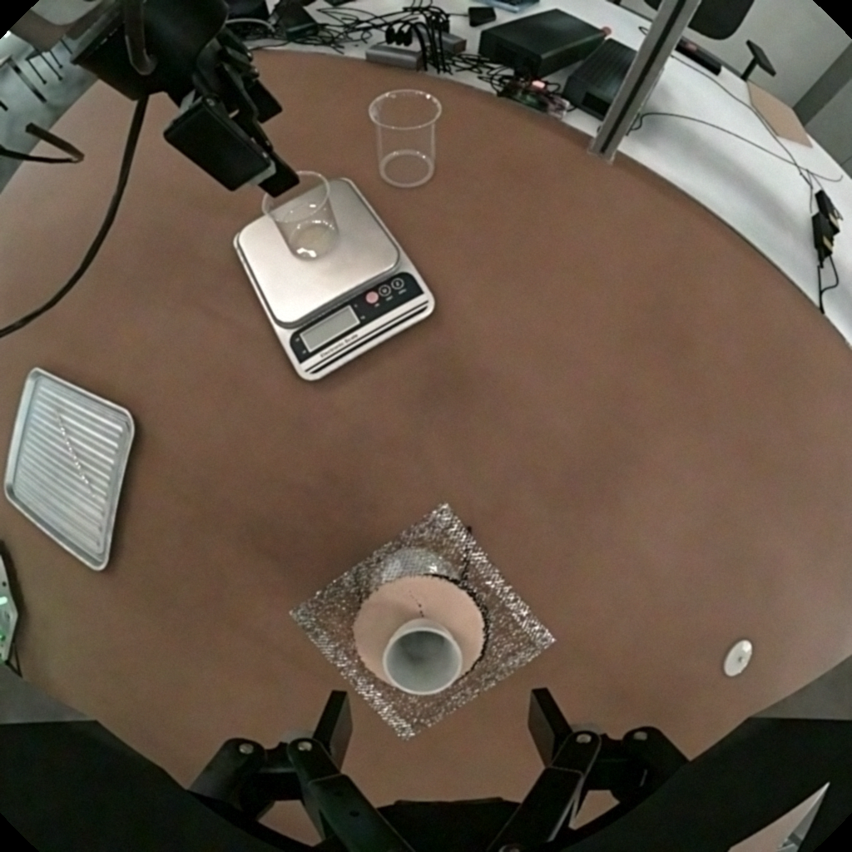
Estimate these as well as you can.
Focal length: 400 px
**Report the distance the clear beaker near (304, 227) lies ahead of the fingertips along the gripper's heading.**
About 10.8 centimeters, forward only.

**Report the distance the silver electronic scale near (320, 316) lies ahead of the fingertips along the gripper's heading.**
About 17.9 centimeters, forward only.

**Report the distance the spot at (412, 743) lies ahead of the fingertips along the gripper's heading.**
About 20.8 centimeters, forward only.

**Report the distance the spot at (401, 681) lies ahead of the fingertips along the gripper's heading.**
About 4.8 centimeters, forward only.

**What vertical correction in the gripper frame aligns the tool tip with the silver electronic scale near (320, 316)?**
The up/down offset of the silver electronic scale near (320, 316) from the tool axis, in gripper coordinates, is 25.1 centimeters up.

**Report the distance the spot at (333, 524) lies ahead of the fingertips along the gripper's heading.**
About 20.6 centimeters, forward only.

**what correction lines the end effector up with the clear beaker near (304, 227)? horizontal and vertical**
The move is 10.8 centimeters to the left and 30.5 centimeters up.

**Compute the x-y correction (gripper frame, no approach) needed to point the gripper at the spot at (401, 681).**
The in-plane displacement from the gripper axis to the spot at (401, 681) amounts to 2.0 centimeters to the left and 1.5 centimeters down.

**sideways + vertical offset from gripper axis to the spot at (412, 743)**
To line the gripper up with the spot at (412, 743) in its own frame, it should move 2.1 centimeters to the left and 19.0 centimeters down.

